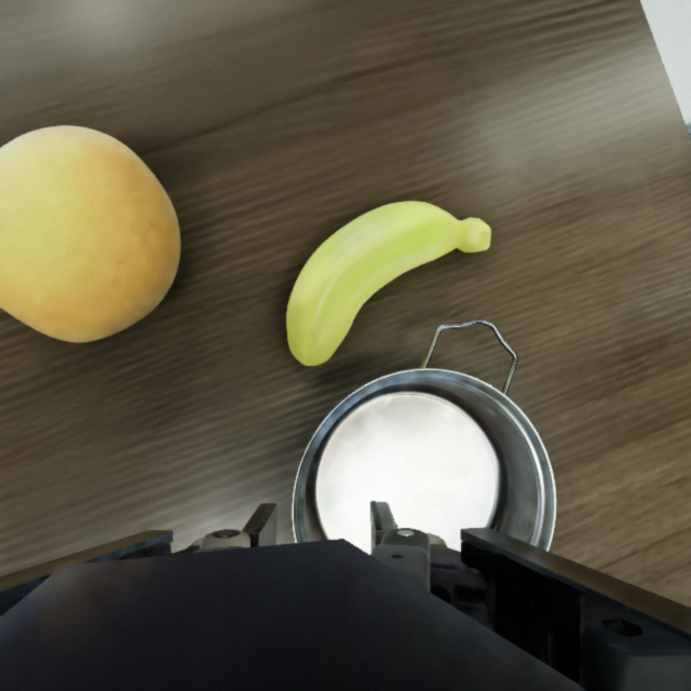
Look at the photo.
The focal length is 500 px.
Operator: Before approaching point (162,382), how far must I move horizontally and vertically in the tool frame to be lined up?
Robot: 66mm to the left, 52mm up
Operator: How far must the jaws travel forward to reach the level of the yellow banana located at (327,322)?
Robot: about 10mm
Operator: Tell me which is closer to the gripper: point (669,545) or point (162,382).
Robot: point (162,382)
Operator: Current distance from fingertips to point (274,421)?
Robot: about 54mm
